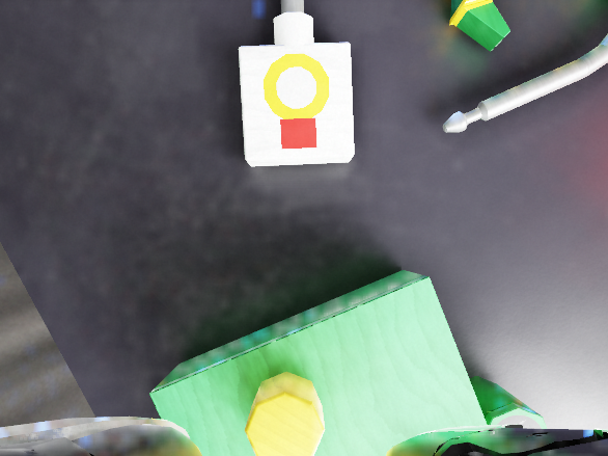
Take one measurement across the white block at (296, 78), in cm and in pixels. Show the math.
Real size: about 3.4 cm
Edge pixels: (240, 81), (351, 77)
Size in pixels = sqrt((351 - 240)^2 + (81 - 77)^2) = 111 px
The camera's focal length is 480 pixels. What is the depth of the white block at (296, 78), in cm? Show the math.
Depth = focal length * real size / size in pixels = 480 * 3.4 / 111 = 14.7 cm
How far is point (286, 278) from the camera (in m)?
0.166
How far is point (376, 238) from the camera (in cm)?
16.5
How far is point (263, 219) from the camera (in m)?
0.163
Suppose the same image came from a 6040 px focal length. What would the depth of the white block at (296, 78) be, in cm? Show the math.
Depth = focal length * real size / size in pixels = 6040 * 3.4 / 111 = 185.0 cm
